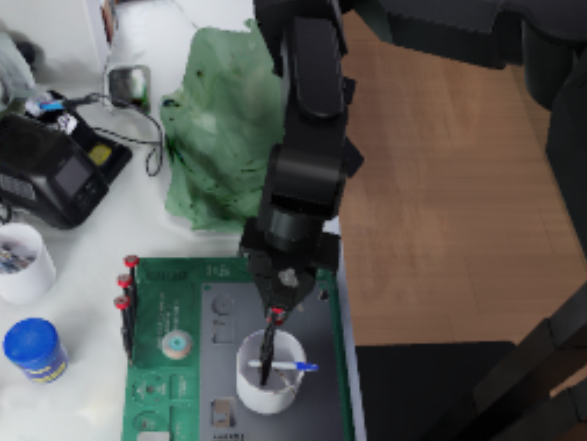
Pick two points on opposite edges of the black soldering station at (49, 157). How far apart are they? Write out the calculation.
Real size ≈ 17.9 cm
Edge pixels: (10, 208), (80, 118)
Size in the image = √((80 − 10)² + (208 − 118)²) = 114 px
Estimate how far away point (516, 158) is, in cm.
214.9
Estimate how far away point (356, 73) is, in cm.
230.3
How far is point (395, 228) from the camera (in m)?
1.931
